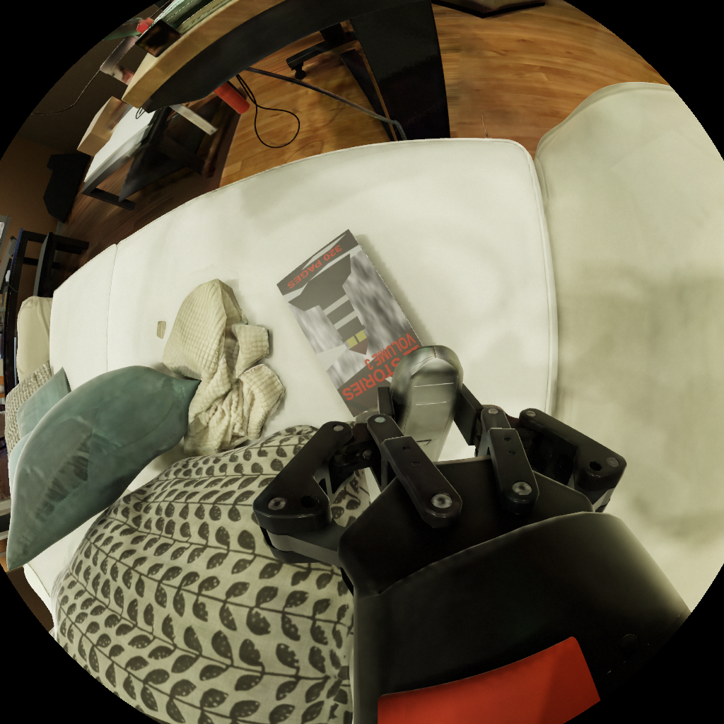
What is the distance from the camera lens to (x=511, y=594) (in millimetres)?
27

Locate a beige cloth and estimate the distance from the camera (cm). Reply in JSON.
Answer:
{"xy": [203, 348], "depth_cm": 31.3}

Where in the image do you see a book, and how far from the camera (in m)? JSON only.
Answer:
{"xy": [334, 324], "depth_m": 0.294}

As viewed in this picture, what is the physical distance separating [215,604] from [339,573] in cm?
9.9

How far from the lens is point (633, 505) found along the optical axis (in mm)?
143

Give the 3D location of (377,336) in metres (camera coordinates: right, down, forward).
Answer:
(0.015, -0.026, 0.285)

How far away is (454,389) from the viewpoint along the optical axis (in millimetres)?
137

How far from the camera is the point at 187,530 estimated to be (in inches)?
7.10

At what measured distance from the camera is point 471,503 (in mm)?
75

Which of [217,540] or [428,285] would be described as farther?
[428,285]

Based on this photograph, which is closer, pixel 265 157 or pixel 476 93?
pixel 476 93

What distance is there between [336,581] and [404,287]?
286 millimetres

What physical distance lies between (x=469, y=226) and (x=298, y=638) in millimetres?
393

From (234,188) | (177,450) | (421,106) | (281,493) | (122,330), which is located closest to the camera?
(281,493)

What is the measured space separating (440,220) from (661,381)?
27.0 cm

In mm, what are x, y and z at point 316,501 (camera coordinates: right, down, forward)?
(-14, 43, 79)

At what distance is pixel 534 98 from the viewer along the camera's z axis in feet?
1.962

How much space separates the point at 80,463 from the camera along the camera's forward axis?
19.0 centimetres

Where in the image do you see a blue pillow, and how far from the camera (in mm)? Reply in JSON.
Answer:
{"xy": [87, 440], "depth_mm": 208}

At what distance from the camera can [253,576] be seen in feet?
0.487
